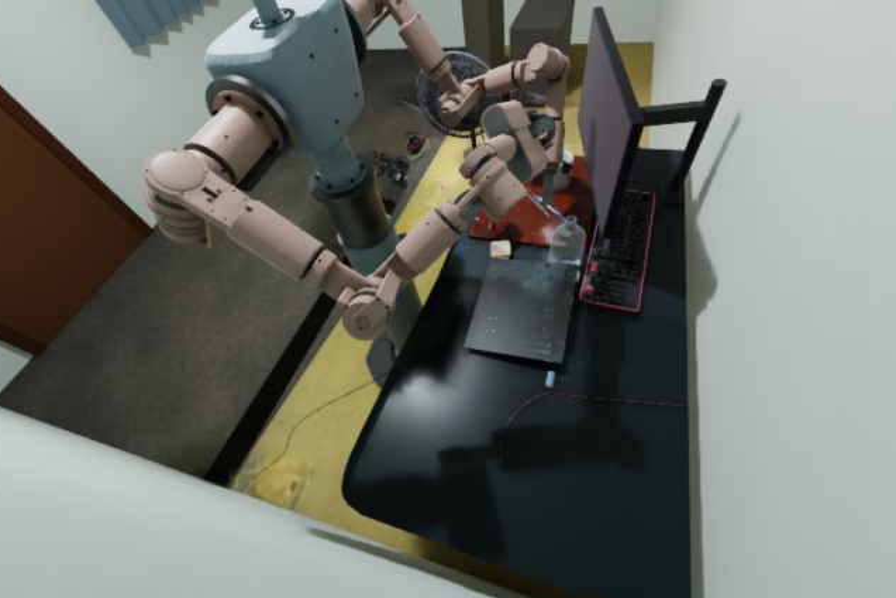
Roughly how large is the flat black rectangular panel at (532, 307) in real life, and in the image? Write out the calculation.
True span ≈ 24.1 cm
Opposite edges: (478, 299), (570, 314)
Apparent span = sqrt((570 - 478)^2 + (314 - 299)^2) = 93 px
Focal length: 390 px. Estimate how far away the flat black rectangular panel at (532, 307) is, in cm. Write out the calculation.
Distance = focal length * true span / apparent span = 390 * 24.1 / 93 = 101.1 cm
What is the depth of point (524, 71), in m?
1.015
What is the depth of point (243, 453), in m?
1.702
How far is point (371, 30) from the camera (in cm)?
106.7
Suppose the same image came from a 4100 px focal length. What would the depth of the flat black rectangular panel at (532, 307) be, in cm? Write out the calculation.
Distance = focal length * true span / apparent span = 4100 * 24.1 / 93 = 1062.5 cm
